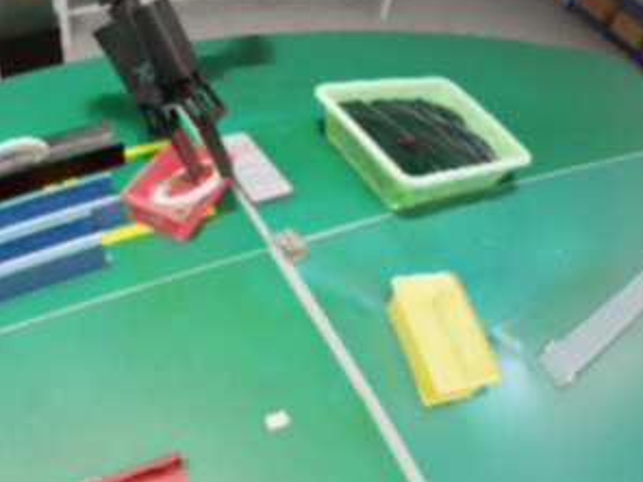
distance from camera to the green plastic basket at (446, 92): 936 mm
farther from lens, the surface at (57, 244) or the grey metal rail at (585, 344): the grey metal rail at (585, 344)
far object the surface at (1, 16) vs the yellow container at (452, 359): the surface at (1, 16)
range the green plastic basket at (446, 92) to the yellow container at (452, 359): 566 mm
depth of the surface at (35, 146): 553 mm
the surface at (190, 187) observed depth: 672 mm
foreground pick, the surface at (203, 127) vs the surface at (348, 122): the surface at (203, 127)
